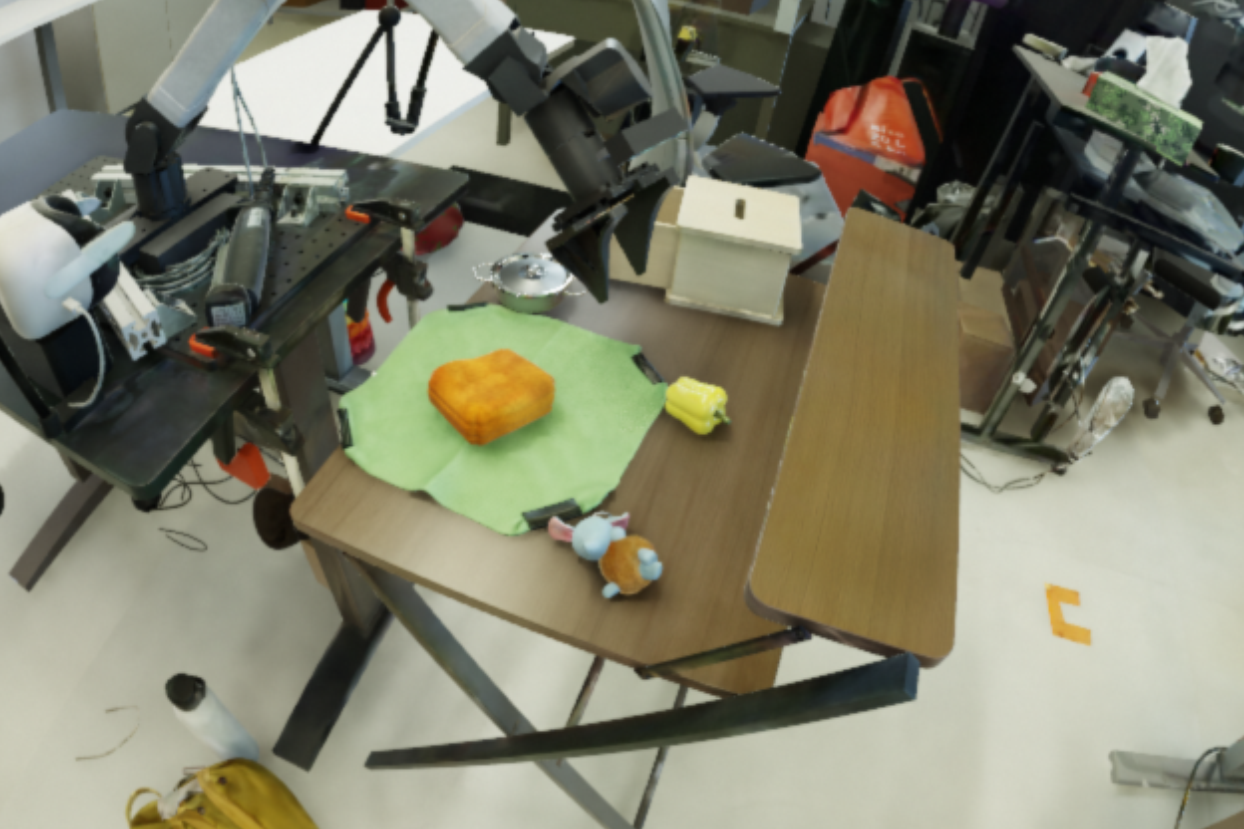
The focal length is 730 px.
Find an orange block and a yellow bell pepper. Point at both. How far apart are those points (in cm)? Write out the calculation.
Orange block: at (517, 389), depth ~ 67.0 cm
Yellow bell pepper: at (706, 409), depth ~ 71.6 cm
Gap across the image ~ 17.8 cm
Depth gap = 71.6 - 67.0 = 4.6 cm
Distance = sqrt(gap across the image**2 + depth gap**2) = sqrt(17.8**2 + 4.6**2) = 18.4 cm
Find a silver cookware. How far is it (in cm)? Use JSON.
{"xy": [539, 279], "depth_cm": 82.9}
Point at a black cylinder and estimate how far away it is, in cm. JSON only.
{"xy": [240, 252], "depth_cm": 62.2}
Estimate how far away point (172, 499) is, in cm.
130.2
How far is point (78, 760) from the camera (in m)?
0.88
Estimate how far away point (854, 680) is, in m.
0.47
